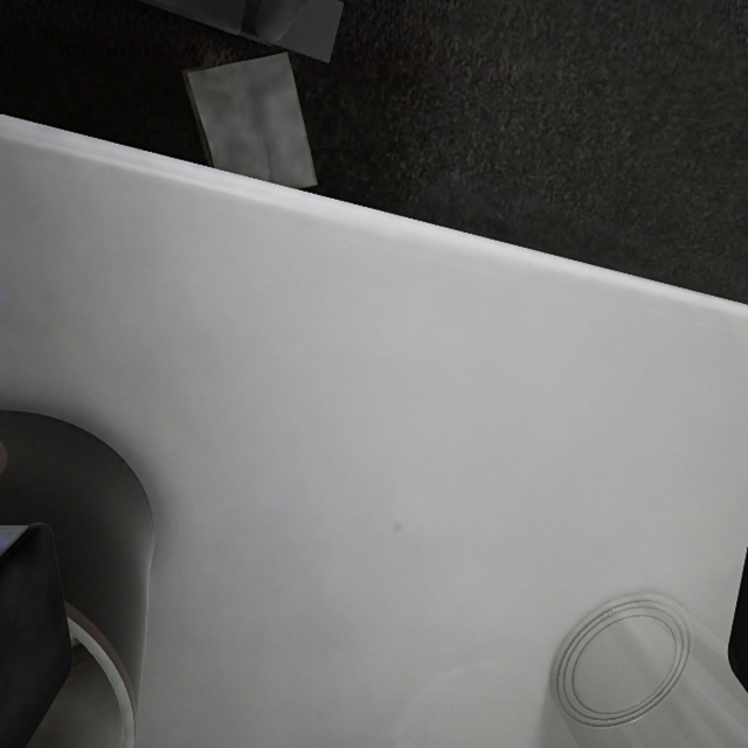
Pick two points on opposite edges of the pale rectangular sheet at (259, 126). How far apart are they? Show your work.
Real span ≈ 15.1 cm
Edge pixels: (206, 139), (302, 117)
Span in pixels = √((302 − 206)² + (139 − 117)²) = 98 px
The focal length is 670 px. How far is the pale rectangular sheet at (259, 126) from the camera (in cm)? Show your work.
Depth = focal length × real span / span in pixels = 670 × 15.1 / 98 = 103.2 cm
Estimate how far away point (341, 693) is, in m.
0.272
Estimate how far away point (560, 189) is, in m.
1.187
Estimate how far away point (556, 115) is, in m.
1.146
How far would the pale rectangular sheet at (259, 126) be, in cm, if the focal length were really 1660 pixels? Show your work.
Depth = focal length × real span / span in pixels = 1660 × 15.1 / 98 = 255.8 cm
